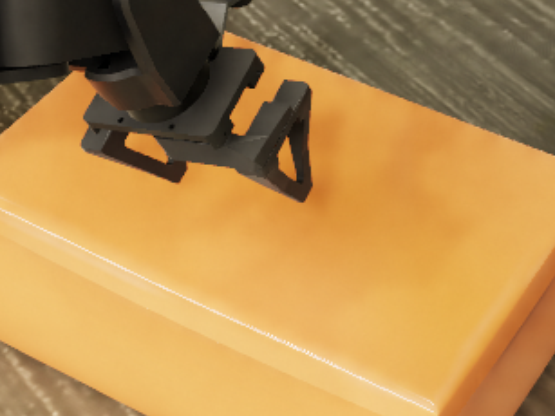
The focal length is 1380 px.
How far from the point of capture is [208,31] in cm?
79.7

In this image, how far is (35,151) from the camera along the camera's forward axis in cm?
102.1

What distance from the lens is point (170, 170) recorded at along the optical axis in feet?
3.021

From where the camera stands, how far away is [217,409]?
3.208ft

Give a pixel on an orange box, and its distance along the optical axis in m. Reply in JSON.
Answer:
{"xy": [174, 360], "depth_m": 0.966}

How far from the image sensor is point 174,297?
916 mm

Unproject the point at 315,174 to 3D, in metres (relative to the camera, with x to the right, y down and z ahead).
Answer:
(0.027, -0.024, 0.993)

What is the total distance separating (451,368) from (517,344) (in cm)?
10.3

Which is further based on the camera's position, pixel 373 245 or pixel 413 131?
pixel 413 131

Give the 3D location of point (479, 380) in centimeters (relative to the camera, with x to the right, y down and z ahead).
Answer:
(12.9, 11.0, 86.9)

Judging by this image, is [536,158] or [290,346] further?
[536,158]

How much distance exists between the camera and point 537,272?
2.992 feet

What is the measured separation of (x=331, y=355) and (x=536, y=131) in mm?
479

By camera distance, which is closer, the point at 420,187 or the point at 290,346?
the point at 290,346

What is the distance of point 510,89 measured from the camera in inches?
51.63

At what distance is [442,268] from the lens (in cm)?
91.7

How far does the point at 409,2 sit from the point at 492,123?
202mm

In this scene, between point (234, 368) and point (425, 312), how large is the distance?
5.35 inches
